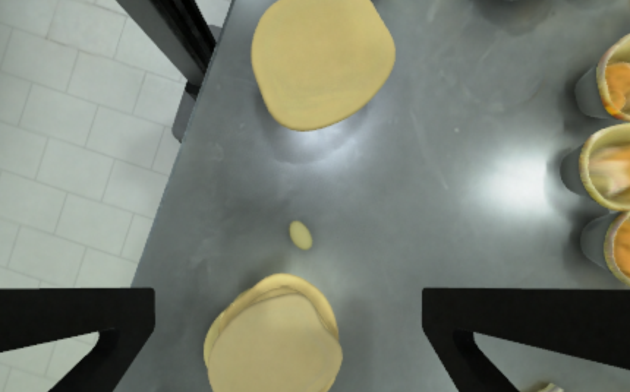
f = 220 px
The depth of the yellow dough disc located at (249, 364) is 111 mm.
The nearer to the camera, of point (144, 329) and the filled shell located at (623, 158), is point (144, 329).
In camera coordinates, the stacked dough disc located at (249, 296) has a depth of 121 mm.
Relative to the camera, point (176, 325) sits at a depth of 136 mm.
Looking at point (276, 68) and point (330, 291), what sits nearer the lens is point (276, 68).
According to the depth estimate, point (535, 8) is 167 mm from the camera.
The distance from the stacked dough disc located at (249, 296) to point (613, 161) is 237 mm.
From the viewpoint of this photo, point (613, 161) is 155 mm away.
